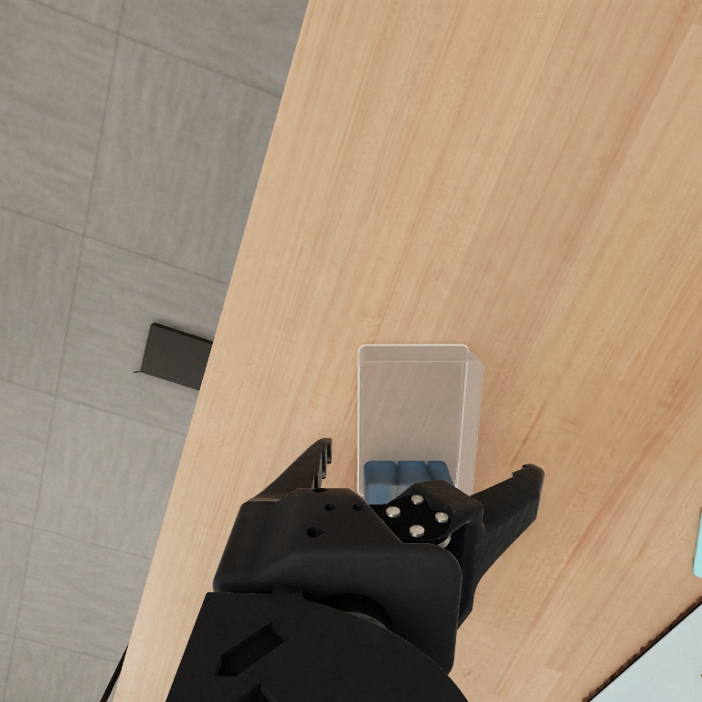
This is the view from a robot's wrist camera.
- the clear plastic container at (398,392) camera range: 227 millimetres
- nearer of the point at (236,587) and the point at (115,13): The point at (236,587)
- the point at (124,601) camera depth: 1211 millimetres
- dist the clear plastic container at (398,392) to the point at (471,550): 100 millimetres
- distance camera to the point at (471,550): 136 millimetres
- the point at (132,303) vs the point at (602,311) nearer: The point at (602,311)
